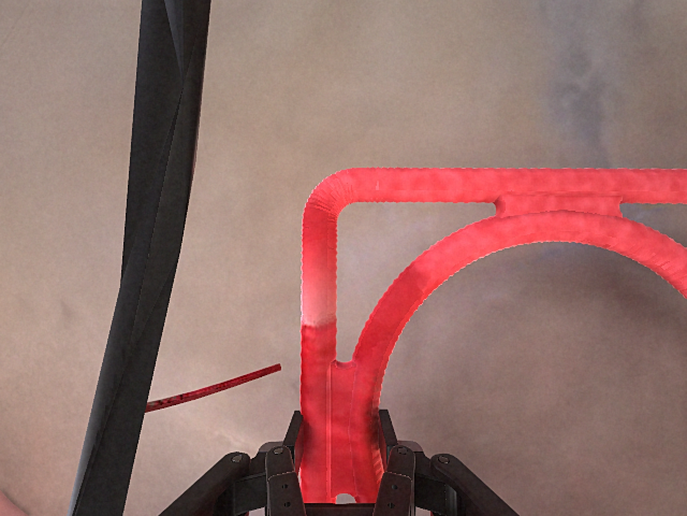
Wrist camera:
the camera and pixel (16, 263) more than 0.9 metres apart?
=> nope
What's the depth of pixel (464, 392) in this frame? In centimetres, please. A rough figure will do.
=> about 27 centimetres
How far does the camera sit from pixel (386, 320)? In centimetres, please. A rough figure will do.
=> about 17 centimetres
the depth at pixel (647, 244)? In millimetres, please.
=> about 175 millimetres
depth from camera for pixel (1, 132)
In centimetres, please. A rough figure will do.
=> about 41 centimetres
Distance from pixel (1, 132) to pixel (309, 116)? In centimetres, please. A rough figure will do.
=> about 47 centimetres
